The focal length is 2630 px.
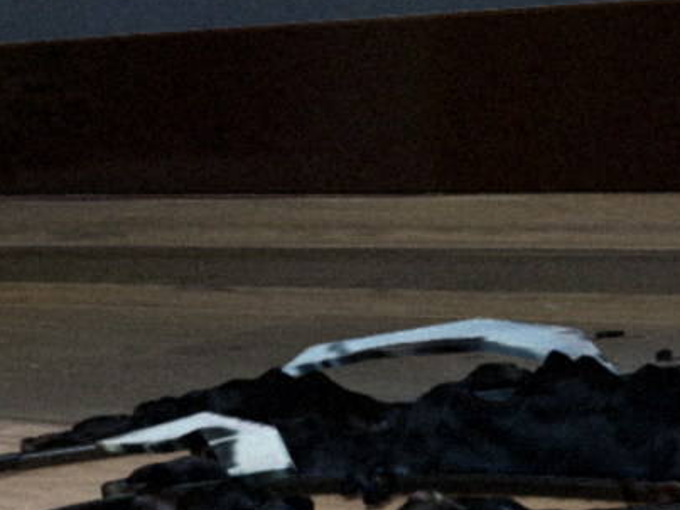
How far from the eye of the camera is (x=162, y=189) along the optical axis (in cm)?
126.9

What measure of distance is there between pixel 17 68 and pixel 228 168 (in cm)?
15.6

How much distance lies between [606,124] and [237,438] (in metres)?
0.599

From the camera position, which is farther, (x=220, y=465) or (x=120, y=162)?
(x=120, y=162)

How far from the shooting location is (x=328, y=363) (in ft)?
1.969

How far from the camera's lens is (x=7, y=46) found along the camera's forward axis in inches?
52.53

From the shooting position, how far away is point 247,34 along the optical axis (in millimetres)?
1214

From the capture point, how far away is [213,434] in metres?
0.504

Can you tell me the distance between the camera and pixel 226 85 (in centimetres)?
122.8

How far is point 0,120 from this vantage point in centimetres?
134.6

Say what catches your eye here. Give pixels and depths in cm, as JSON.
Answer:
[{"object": "curved white scrap", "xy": [436, 336], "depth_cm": 59.9}, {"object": "angular white scrap", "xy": [226, 434], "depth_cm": 50.3}]

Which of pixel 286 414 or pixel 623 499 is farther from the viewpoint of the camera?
pixel 286 414

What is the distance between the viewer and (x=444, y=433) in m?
0.529

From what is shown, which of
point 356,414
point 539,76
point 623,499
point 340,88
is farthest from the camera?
point 340,88

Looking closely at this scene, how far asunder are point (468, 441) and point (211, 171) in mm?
729

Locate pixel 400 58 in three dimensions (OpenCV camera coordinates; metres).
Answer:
(0.026, -0.086, 1.151)

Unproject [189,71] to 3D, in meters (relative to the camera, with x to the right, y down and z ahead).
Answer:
(-0.071, -0.087, 1.244)
